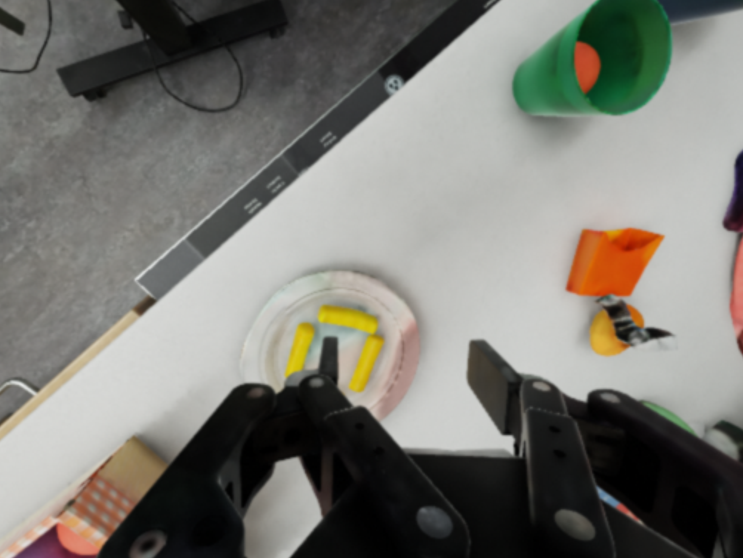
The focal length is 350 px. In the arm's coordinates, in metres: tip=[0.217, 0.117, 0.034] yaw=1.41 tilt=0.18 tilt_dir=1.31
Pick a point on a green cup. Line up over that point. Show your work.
Green cup: pixel (545, 80)
Going straight down, the gripper lands at: (347, 279)
Gap right in the picture ≈ 0.139 m
Gap up in the picture ≈ 0.157 m
Picture right, in the arm's axes = (cos(yaw), sin(yaw)) = (cos(1.41), sin(1.41)) = (0.160, 0.987)
Picture up, in the arm's axes = (-sin(yaw), cos(yaw)) = (-0.987, 0.160)
Move = gap right × picture right + gap up × picture up = 0.139 × (0.160, 0.987) + 0.157 × (-0.987, 0.160) = (-0.133, 0.162) m
New position = tip + move = (0.217, 0.117) + (-0.133, 0.162) = (0.084, 0.279) m
Length of the move = √((-0.133)² + 0.162²) = 0.210 m
Lined up before moving (within 0.02 m)? 0.210 ≥ 0.02, so no
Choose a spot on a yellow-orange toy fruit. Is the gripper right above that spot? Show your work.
Yellow-orange toy fruit: pixel (610, 330)
Going straight down, the gripper lands at: (347, 279)
Gap right in the picture ≈ 0.258 m
Gap up in the picture ≈ -0.054 m
Picture right, in the arm's axes = (cos(yaw), sin(yaw)) = (cos(1.41), sin(1.41)) = (0.160, 0.987)
Picture up, in the arm's axes = (-sin(yaw), cos(yaw)) = (-0.987, 0.160)
Move = gap right × picture right + gap up × picture up = 0.258 × (0.160, 0.987) + (-0.054) × (-0.987, 0.160) = (0.095, 0.246) m
New position = tip + move = (0.217, 0.117) + (0.095, 0.246) = (0.312, 0.363) m
Length of the move = √(0.095² + 0.246²) = 0.264 m
Lined up (within 0.02 m)? 0.264 ≥ 0.02, so no
